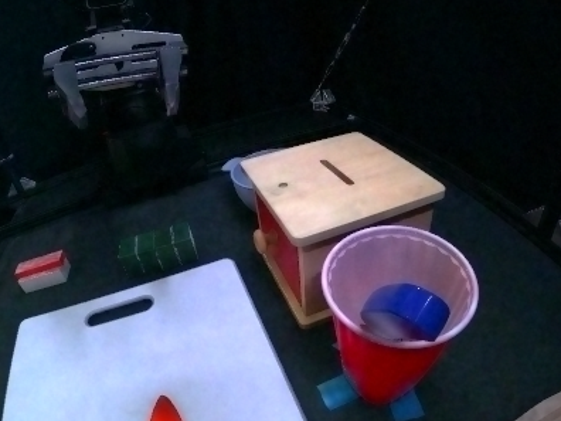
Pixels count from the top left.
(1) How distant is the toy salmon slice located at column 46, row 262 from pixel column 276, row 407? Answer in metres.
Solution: roughly 0.341 m
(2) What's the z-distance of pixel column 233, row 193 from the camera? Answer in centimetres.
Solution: roughly 52.5 cm
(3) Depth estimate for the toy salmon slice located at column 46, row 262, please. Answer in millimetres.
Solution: roughly 370 mm
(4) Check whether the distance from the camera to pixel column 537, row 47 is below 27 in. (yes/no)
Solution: yes
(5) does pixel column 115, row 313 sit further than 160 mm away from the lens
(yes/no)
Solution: yes
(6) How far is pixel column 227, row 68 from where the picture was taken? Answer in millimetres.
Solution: roughly 706 mm
